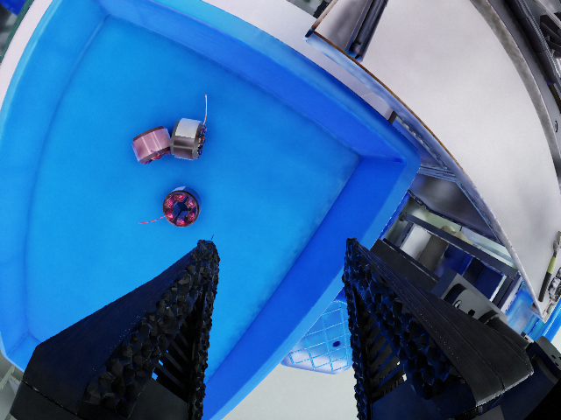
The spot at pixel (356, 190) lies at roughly 0.236 metres from the camera.
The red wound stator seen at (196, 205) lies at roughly 0.217 metres from the camera.
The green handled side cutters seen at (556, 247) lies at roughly 0.215 metres from the camera.
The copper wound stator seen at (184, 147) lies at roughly 0.188 metres from the camera.
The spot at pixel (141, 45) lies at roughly 0.182 metres from the camera.
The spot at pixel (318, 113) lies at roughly 0.207 metres from the camera.
